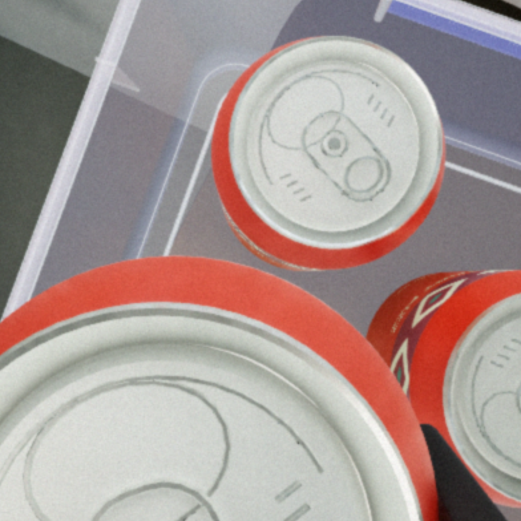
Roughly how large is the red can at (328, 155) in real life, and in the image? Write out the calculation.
Physical size ≈ 6.2 cm
Endpoints: (328, 35), (328, 269)
Size in pixels = 269 − 35 = 234 px
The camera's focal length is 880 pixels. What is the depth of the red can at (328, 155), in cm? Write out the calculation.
Distance = focal length × physical size ÷ size in pixels = 880 × 6.2 ÷ 234 = 23.3 cm
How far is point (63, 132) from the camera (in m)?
1.09
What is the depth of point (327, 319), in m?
0.10
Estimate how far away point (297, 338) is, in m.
0.10
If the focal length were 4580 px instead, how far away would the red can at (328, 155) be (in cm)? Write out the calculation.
Distance = focal length × physical size ÷ size in pixels = 4580 × 6.2 ÷ 234 = 121.4 cm
